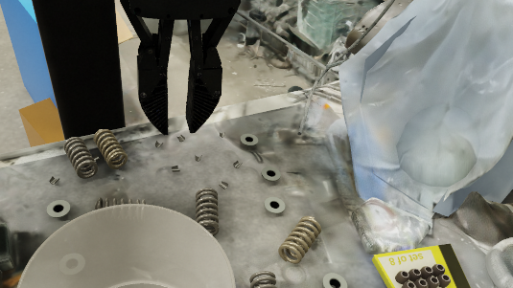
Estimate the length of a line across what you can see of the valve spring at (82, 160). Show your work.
True size ~ 5.8 cm
Endpoints: (70, 137), (91, 177)
Apparent size = sqrt((91 - 70)**2 + (177 - 137)**2) = 45 px
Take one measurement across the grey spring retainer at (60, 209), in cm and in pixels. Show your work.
True size ~ 2.6 cm
Endpoints: (46, 209), (70, 209)
Apparent size = 70 - 46 = 24 px
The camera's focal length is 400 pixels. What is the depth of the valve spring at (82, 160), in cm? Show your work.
Depth = focal length * true size / apparent size = 400 * 5.8 / 45 = 51.6 cm
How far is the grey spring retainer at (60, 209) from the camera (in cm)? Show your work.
Depth = focal length * true size / apparent size = 400 * 2.6 / 24 = 43.3 cm
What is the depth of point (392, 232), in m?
0.438
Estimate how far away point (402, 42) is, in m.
0.475
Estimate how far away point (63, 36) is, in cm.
76.7
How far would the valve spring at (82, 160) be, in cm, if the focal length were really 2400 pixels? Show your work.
Depth = focal length * true size / apparent size = 2400 * 5.8 / 45 = 309.3 cm
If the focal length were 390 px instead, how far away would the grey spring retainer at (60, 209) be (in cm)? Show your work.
Depth = focal length * true size / apparent size = 390 * 2.6 / 24 = 42.2 cm
